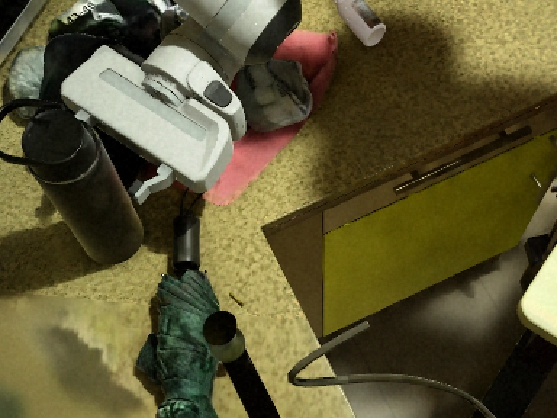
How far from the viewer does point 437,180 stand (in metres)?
1.249

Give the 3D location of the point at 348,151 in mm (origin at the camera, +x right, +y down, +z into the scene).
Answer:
(86, -70, 1065)

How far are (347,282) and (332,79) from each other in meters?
0.469

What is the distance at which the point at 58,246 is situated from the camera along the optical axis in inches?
40.58

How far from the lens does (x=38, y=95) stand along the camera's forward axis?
1070mm

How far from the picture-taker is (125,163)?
103.6 cm

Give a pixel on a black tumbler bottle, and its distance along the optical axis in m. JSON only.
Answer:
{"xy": [83, 205], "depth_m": 0.863}

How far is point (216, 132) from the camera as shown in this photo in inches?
35.46

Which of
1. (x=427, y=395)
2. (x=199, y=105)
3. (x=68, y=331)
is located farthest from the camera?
(x=427, y=395)

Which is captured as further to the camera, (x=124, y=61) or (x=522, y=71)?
(x=522, y=71)

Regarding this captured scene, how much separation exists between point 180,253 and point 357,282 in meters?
0.582

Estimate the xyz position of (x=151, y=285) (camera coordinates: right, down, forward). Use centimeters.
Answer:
(-14.7, 8.8, 100.6)

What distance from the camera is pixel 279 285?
3.280ft

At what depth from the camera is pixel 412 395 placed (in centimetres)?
179.7

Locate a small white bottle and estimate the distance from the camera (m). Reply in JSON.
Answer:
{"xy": [374, 26], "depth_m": 1.094}

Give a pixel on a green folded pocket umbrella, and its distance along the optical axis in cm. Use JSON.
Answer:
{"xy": [174, 367], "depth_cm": 91.0}

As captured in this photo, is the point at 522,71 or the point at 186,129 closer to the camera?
the point at 186,129

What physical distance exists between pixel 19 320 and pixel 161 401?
0.638ft

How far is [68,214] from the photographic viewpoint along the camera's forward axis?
2.895 ft

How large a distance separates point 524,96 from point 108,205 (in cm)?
53.6
